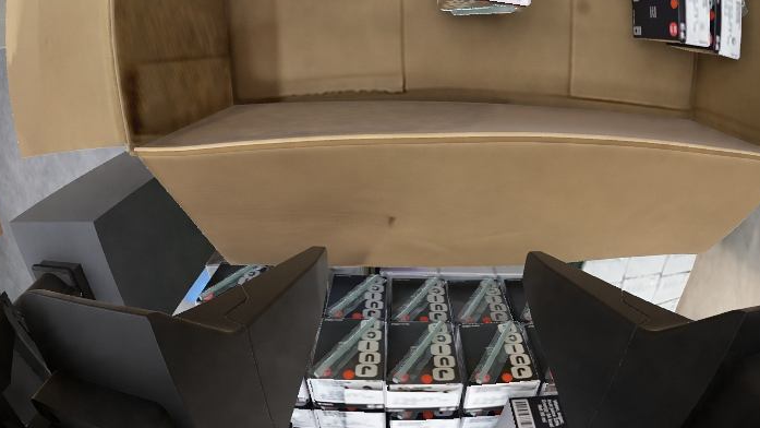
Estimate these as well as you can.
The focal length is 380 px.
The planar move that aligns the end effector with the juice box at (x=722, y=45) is 218 millimeters right and 100 millimeters up.
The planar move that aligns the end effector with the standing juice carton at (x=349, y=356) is 39 millimeters left and 116 millimeters down.
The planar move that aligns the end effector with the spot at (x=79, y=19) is 163 millimeters left and 98 millimeters up.
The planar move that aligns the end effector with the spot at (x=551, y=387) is 96 millimeters right and 135 millimeters down.
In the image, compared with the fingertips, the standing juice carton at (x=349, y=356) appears lower.
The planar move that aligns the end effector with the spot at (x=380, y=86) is 22 millimeters left and 43 millimeters up.
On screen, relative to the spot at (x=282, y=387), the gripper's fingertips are higher.
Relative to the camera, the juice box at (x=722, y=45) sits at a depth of 175 millimeters.
